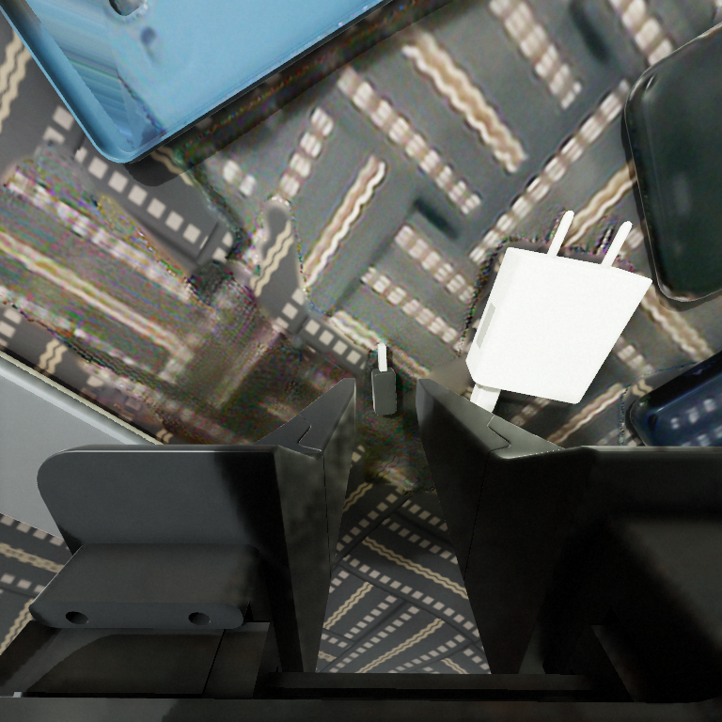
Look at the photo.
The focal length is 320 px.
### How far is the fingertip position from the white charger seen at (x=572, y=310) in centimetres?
7.6

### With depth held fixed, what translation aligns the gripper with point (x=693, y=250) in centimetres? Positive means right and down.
(11.8, -4.5)

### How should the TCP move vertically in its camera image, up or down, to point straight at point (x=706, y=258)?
up

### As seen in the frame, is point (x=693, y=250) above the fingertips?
yes

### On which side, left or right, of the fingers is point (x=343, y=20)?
left

